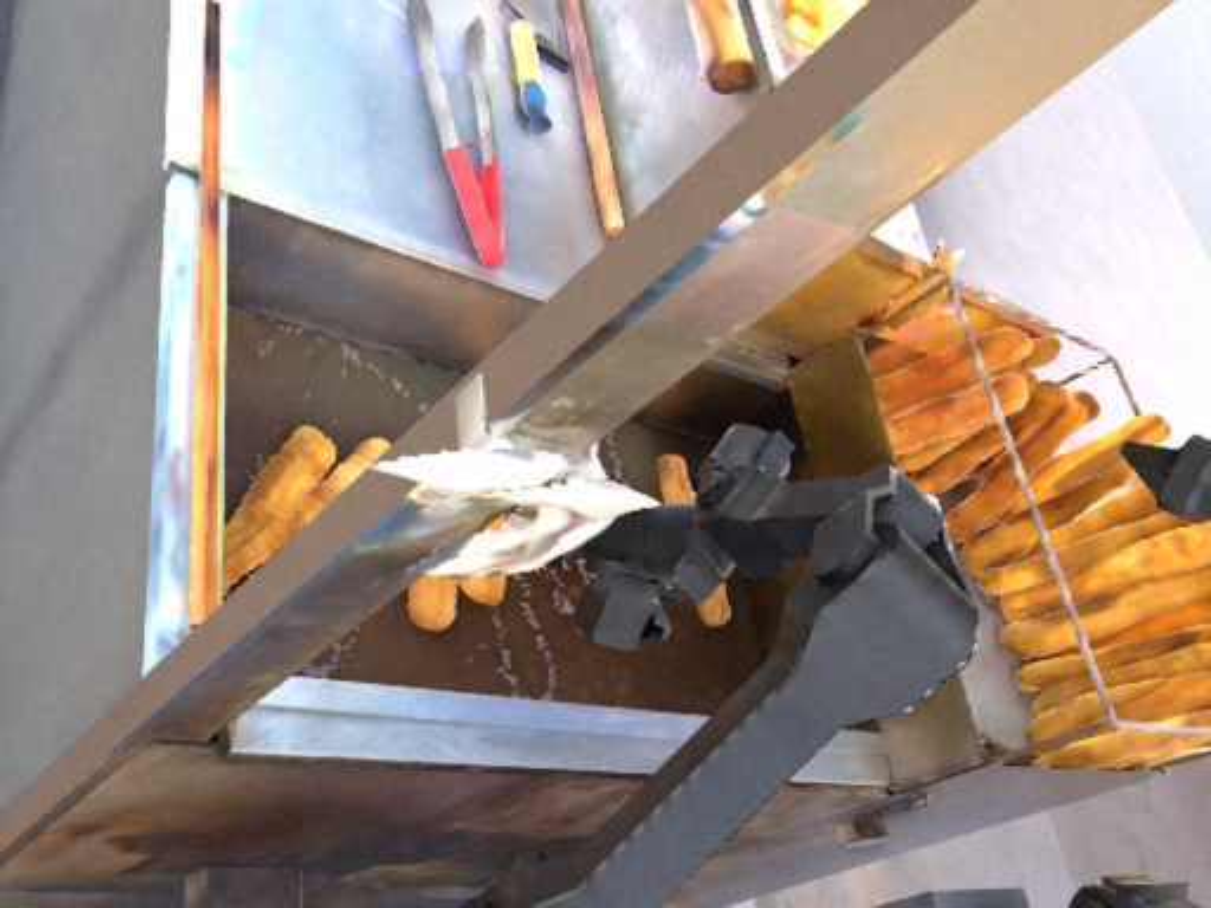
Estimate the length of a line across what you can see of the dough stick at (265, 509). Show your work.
Real size ≈ 4.2 cm
Edges: (245, 496), (290, 525)
Size in pixels = √((290 - 245)² + (525 - 496)²) = 54 px
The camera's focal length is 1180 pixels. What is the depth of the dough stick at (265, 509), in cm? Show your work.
Depth = focal length · real size / size in pixels = 1180 · 4.2 / 54 = 91.8 cm
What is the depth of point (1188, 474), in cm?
87.9
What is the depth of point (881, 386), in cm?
127.6
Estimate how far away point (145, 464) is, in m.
0.825
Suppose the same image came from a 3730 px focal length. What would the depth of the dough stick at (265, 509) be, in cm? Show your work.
Depth = focal length · real size / size in pixels = 3730 · 4.2 / 54 = 290.1 cm
